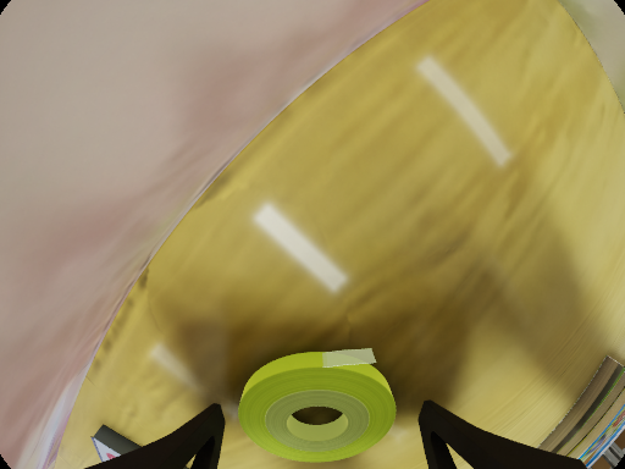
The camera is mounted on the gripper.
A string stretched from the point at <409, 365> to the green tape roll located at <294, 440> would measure 6 centimetres.
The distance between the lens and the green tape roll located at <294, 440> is 9 centimetres.
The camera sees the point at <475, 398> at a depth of 10 centimetres.
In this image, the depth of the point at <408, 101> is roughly 8 centimetres.
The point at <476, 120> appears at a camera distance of 8 centimetres.
